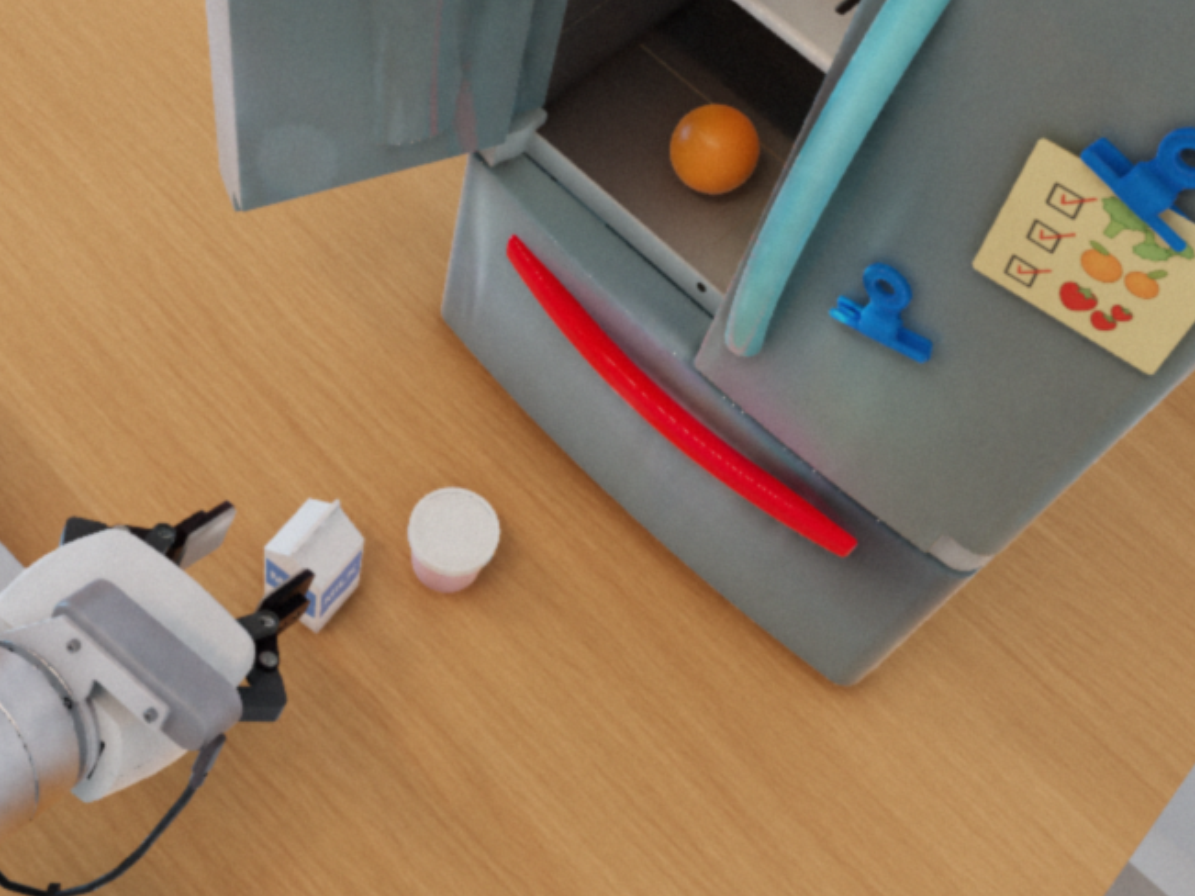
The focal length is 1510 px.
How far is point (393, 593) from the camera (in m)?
0.954
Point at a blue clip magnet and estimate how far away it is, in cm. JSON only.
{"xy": [889, 313], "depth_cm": 67.7}
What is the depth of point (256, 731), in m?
0.900
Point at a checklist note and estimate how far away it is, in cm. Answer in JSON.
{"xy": [1061, 234], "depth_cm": 57.8}
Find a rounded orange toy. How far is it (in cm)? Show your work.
Pixel: (709, 136)
Opposite edges: (714, 104), (714, 194)
Size in the image = 194 - 104 = 90 px
True size: about 4.9 cm
Depth = focal length * true size / size in the image = 1510 * 4.9 / 90 = 82.2 cm
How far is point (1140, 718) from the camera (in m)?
0.980
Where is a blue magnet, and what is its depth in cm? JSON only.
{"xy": [1135, 182], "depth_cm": 53.5}
